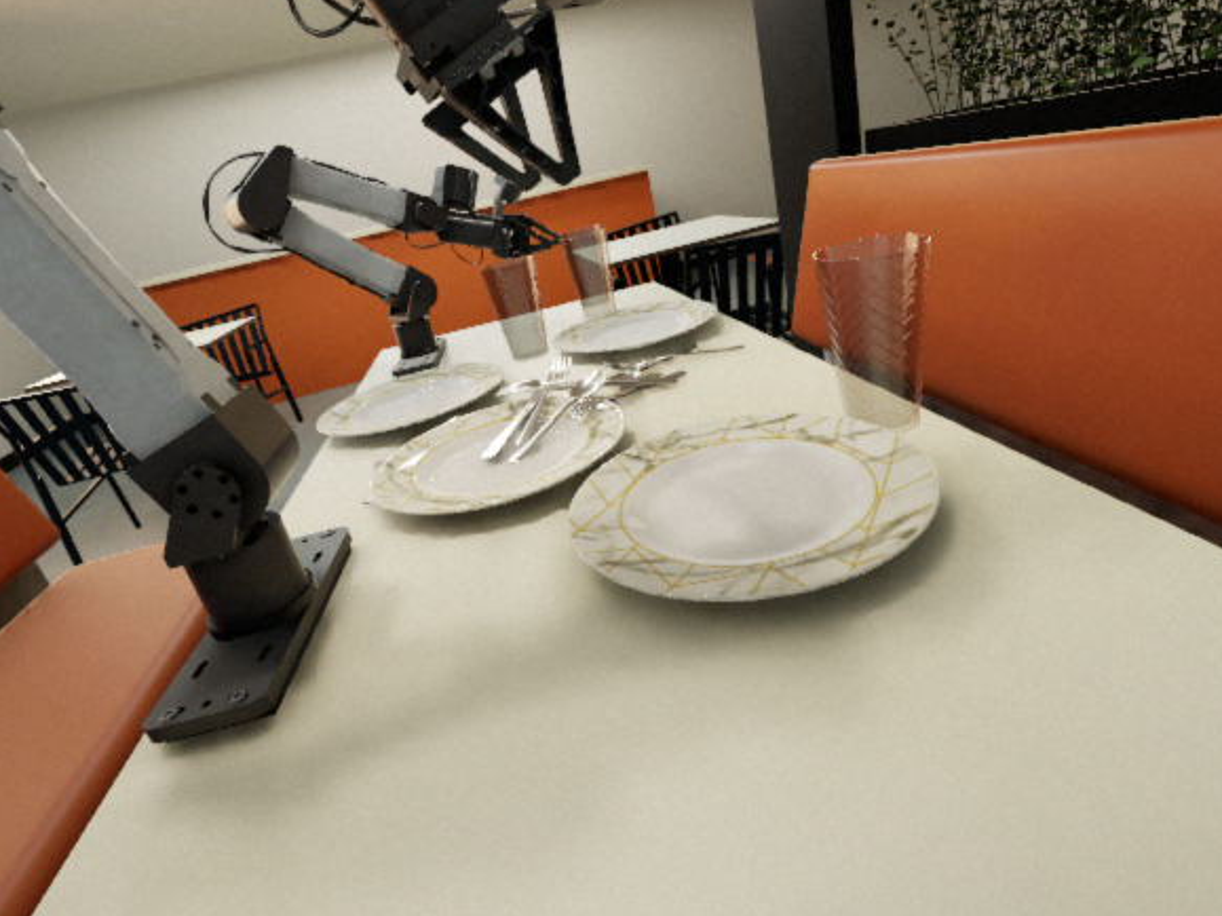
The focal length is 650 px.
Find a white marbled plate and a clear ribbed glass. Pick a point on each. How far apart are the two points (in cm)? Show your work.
White marbled plate: at (682, 317), depth ≈ 100.5 cm
Clear ribbed glass: at (876, 313), depth ≈ 48.0 cm
Offset in the image plane ≈ 11.0 cm
Depth offset = 100.5 - 48.0 = 52.5 cm
Total distance = √(offset in the image plane² + depth offset²) = √(11.0² + 52.5²) = 53.6 cm
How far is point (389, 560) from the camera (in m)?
0.51
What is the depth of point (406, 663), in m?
0.39
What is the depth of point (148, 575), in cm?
131.3
